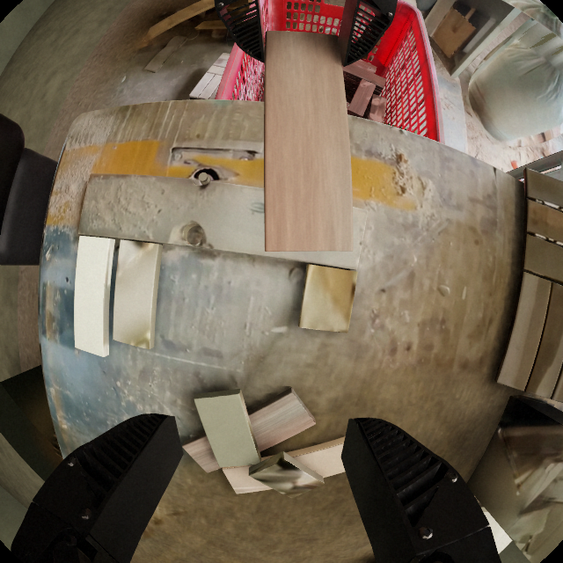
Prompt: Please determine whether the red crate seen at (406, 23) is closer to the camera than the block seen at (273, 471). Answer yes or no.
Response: No

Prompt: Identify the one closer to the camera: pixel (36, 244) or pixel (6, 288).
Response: Pixel (36, 244)

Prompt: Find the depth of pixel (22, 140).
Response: Approx. 19.3 centimetres

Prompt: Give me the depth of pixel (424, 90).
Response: Approx. 41.2 centimetres

